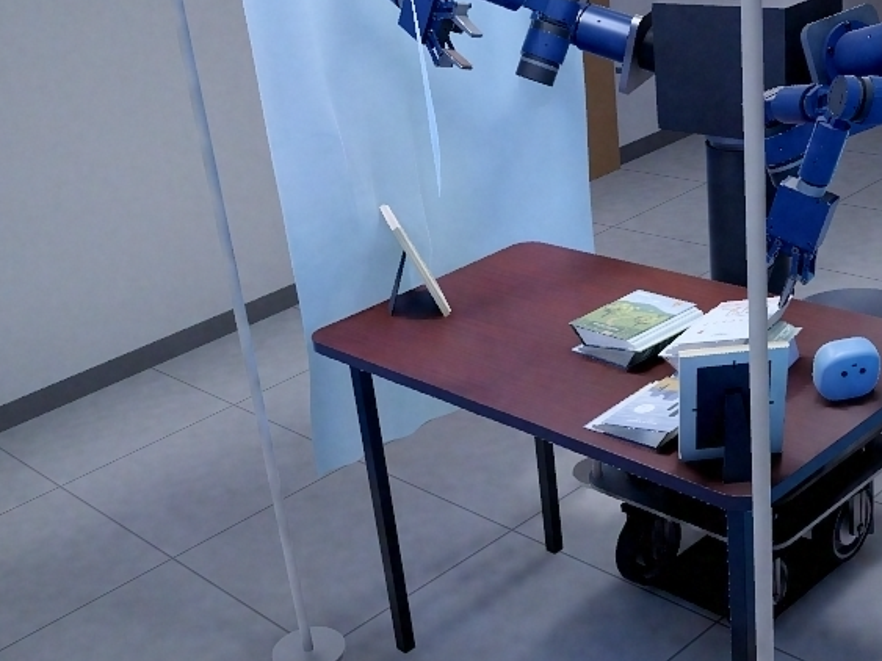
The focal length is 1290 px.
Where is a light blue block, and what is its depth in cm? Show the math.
Location: (843, 362)
Edge pixels: (813, 368), (880, 368)
Span in pixels = 880 - 813 = 67 px
Physical span ~ 9.6 cm
Distance from the camera = focal length * physical span / span in pixels = 1290 * 9.6 / 67 = 184.8 cm
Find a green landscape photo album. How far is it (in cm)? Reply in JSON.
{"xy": [627, 320], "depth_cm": 219.5}
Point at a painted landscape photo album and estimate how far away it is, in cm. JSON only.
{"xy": [654, 423], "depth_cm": 190.3}
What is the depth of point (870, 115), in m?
1.789
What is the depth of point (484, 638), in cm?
275.2
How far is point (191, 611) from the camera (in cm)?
298.7
